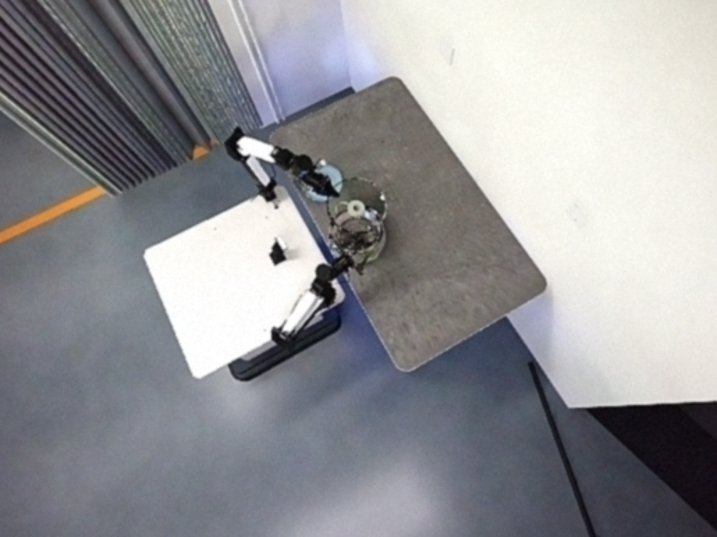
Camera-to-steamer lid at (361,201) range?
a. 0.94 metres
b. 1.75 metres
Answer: b
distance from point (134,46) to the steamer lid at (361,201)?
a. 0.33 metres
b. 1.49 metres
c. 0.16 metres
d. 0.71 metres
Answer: b
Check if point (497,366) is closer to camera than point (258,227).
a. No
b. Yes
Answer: a
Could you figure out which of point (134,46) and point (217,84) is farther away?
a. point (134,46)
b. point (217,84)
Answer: b
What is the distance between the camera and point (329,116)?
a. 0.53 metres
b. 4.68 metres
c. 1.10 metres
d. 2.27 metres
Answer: d
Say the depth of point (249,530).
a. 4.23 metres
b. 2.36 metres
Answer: b
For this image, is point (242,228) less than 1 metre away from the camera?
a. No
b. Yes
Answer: a
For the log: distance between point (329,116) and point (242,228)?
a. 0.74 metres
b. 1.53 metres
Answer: a
